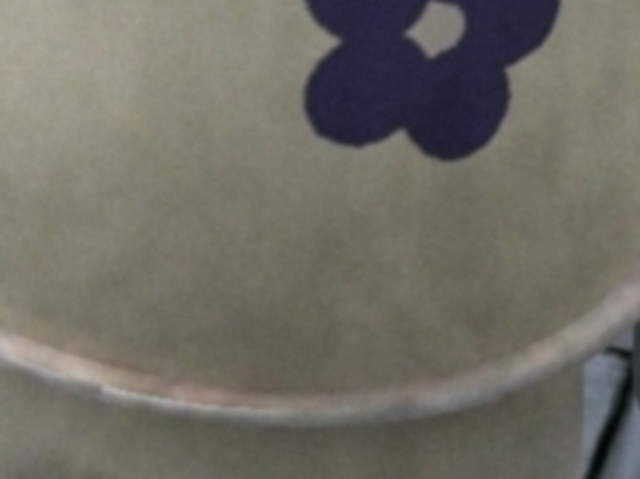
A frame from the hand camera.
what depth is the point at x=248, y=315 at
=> 4 inches
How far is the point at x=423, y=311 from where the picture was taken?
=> 4 inches
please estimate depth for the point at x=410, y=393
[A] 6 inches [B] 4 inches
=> B
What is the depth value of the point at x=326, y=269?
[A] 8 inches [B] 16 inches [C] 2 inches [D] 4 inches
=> D
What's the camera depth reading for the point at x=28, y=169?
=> 4 inches
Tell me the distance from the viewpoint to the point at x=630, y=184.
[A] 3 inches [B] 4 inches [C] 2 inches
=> B
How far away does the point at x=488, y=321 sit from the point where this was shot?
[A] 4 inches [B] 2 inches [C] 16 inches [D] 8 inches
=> A
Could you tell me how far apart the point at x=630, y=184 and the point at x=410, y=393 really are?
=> 1 inch
